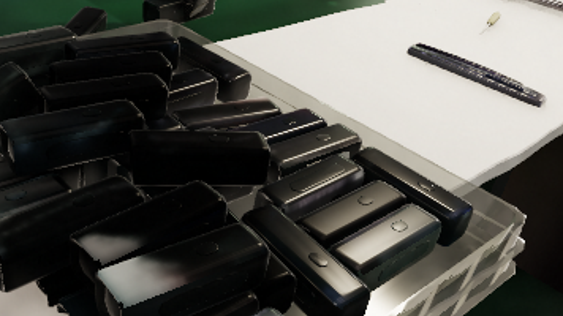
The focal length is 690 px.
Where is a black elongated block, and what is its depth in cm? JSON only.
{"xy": [407, 228], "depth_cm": 47.4}
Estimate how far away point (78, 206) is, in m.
0.391
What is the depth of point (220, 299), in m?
0.378
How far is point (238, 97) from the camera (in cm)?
65.3
